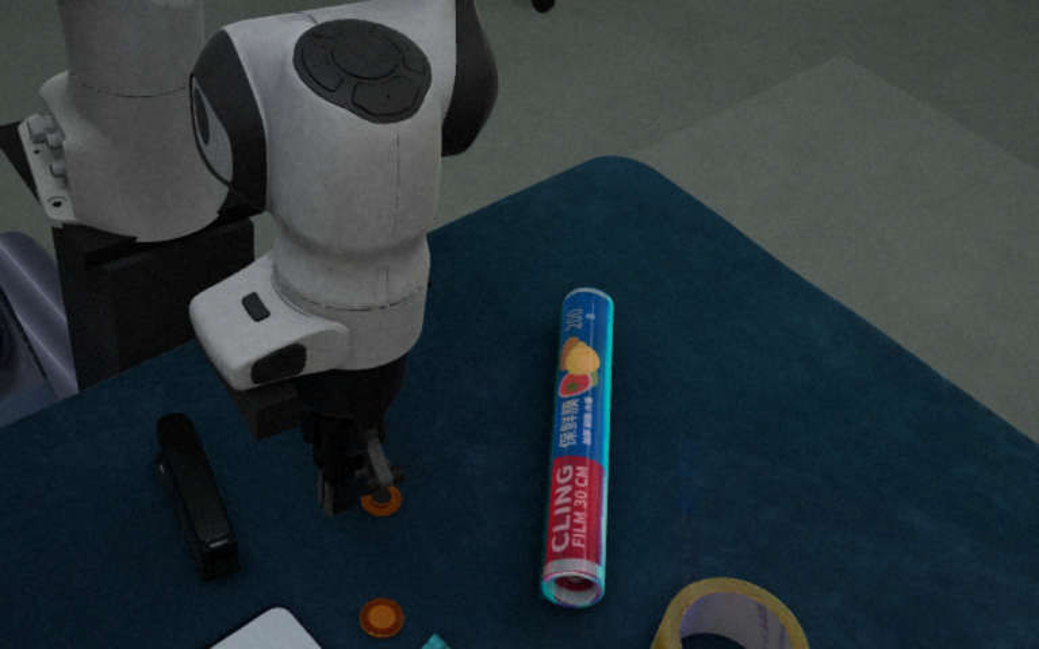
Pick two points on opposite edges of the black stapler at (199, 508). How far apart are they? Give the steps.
Real size ~ 12.4 cm
Edge pixels: (163, 416), (226, 575)
Apparent size = sqrt((226 - 163)**2 + (575 - 416)**2) = 171 px
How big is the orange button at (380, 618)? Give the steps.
Real size ~ 2.9 cm
Edge pixels: (359, 618), (402, 618)
Apparent size = 402 - 359 = 43 px
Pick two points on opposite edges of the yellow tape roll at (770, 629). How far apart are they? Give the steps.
Real size ~ 8.9 cm
Edge pixels: (665, 613), (791, 613)
Apparent size = 791 - 665 = 126 px
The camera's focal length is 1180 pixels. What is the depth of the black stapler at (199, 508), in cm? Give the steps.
Distance = focal length * real size / apparent size = 1180 * 12.4 / 171 = 85.6 cm
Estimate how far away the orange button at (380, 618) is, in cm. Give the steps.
Distance = focal length * real size / apparent size = 1180 * 2.9 / 43 = 79.6 cm
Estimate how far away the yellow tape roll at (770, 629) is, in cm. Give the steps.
Distance = focal length * real size / apparent size = 1180 * 8.9 / 126 = 83.3 cm
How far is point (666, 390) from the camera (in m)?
1.01
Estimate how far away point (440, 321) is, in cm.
103.5
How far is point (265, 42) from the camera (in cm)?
62.5
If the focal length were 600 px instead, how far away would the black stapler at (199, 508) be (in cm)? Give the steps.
Distance = focal length * real size / apparent size = 600 * 12.4 / 171 = 43.5 cm
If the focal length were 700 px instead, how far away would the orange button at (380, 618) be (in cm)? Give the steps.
Distance = focal length * real size / apparent size = 700 * 2.9 / 43 = 47.2 cm
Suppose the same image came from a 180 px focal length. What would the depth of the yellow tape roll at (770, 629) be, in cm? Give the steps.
Distance = focal length * real size / apparent size = 180 * 8.9 / 126 = 12.7 cm
